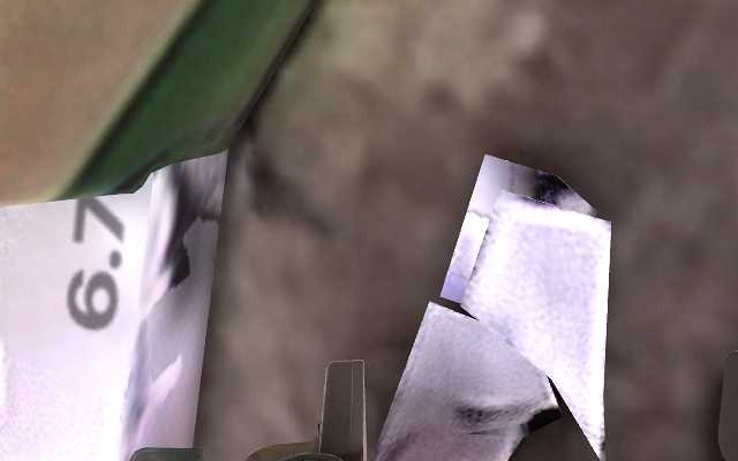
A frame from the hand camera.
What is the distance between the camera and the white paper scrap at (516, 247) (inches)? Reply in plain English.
From the viewpoint of this photo, the white paper scrap at (516, 247) is 5.4 inches away.
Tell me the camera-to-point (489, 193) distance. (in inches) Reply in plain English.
The z-distance from the camera to point (489, 193) is 6.6 inches.
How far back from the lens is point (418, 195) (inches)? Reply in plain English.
Point (418, 195) is at a depth of 7.5 inches.
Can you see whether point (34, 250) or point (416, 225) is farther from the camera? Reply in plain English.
Comparing how far point (34, 250) and point (416, 225) are from the camera, the farther is point (416, 225).
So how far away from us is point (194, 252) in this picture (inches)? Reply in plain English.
In camera coordinates, point (194, 252) has a depth of 7.5 inches.
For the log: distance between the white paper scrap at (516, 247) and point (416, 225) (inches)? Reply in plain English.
The segment joining the white paper scrap at (516, 247) and point (416, 225) has a length of 2.2 inches.
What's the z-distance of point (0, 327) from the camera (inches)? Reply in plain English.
In this image, the depth of point (0, 327) is roughly 6.6 inches.
